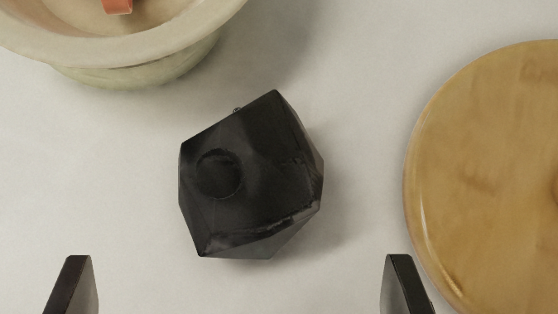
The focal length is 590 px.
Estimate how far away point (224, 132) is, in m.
0.25
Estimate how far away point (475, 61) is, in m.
0.30
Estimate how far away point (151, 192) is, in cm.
29.8
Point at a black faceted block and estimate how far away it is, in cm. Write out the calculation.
Position in the image: (273, 175)
Opposite edges: (185, 222), (315, 147)
Size in the image = sqrt((315 - 185)^2 + (222 - 147)^2) = 150 px
Physical size: about 6.6 cm
Distance from the camera = focal length * physical size / size in the image = 590 * 6.6 / 150 = 26.0 cm
